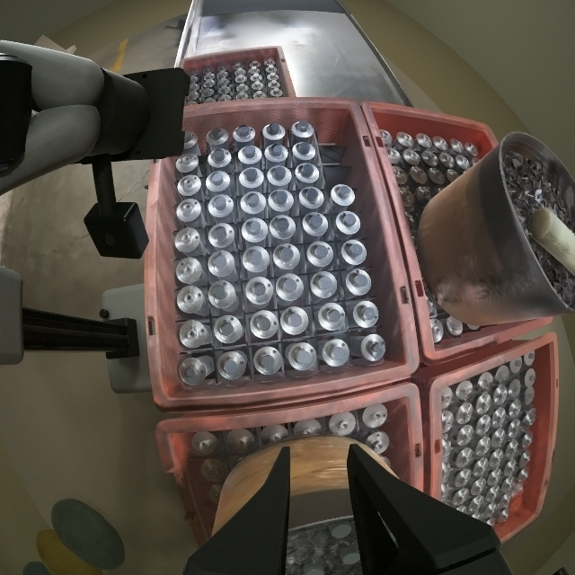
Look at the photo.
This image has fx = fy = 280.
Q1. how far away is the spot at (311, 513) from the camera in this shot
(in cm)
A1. The depth is 13.7 cm.

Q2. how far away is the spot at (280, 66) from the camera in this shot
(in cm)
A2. The depth is 58.7 cm.

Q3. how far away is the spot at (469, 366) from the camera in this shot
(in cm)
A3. The depth is 29.5 cm.

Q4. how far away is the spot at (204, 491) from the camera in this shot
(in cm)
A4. The depth is 30.7 cm.

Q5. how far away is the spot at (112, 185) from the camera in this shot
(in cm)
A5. The depth is 15.8 cm.

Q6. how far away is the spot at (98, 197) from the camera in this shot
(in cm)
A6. The depth is 15.5 cm.

